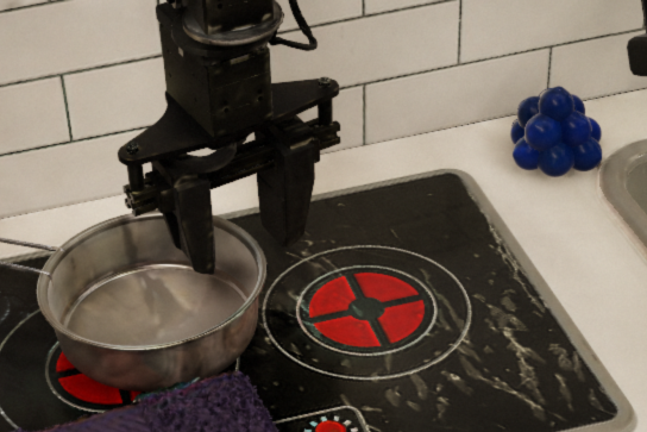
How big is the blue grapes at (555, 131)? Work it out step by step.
Real size ≈ 4.4 cm
Opposite edges: (510, 137), (600, 126)
Size in pixels = √((600 - 510)² + (137 - 126)²) = 91 px
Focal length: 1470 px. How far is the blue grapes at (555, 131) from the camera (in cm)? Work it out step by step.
Distance = focal length × real size / size in pixels = 1470 × 4.4 / 91 = 71.1 cm
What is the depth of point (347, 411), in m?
0.606
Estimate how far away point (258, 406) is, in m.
0.591
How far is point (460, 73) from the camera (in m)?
0.744
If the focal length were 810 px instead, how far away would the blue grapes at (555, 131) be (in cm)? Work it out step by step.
Distance = focal length × real size / size in pixels = 810 × 4.4 / 91 = 39.2 cm
